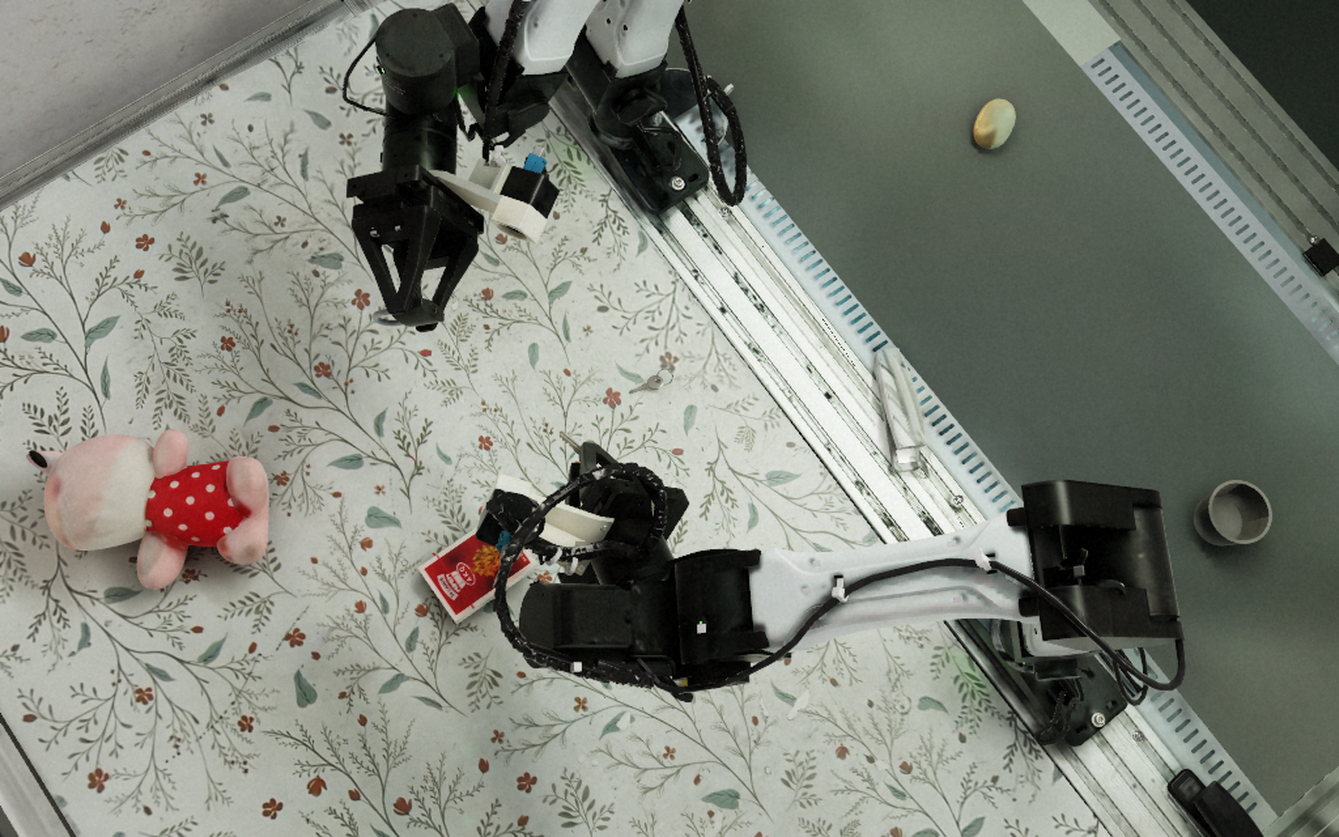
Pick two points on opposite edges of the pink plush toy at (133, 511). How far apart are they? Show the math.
Real size ≈ 17.7 cm
Opposite edges: (49, 529), (267, 483)
Size in pixels = √((267 − 49)² + (529 − 483)²) = 223 px
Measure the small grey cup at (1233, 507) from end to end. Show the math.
Real size ≈ 5.8 cm
Opposite edges: (1233, 480), (1233, 545)
Size in pixels = 545 − 480 = 65 px
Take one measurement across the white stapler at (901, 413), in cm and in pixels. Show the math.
Real size ≈ 11.4 cm
Opposite edges: (890, 349), (912, 470)
Size in pixels = √((912 − 890)² + (470 − 349)²) = 123 px
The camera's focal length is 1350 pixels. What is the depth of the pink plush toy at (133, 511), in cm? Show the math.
Depth = focal length × real size / size in pixels = 1350 × 17.7 / 223 = 107.2 cm
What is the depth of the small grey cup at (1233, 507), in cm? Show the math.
Depth = focal length × real size / size in pixels = 1350 × 5.8 / 65 = 120.5 cm
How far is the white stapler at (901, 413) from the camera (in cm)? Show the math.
Depth = focal length × real size / size in pixels = 1350 × 11.4 / 123 = 125.1 cm
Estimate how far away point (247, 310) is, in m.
1.245
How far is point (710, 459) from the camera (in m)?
1.238
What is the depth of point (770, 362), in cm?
126.8
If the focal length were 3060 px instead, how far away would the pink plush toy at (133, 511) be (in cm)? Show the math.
Depth = focal length × real size / size in pixels = 3060 × 17.7 / 223 = 242.9 cm
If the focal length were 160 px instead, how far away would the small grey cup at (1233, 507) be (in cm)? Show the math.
Depth = focal length × real size / size in pixels = 160 × 5.8 / 65 = 14.3 cm
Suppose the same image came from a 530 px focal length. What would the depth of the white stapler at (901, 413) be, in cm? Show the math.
Depth = focal length × real size / size in pixels = 530 × 11.4 / 123 = 49.1 cm
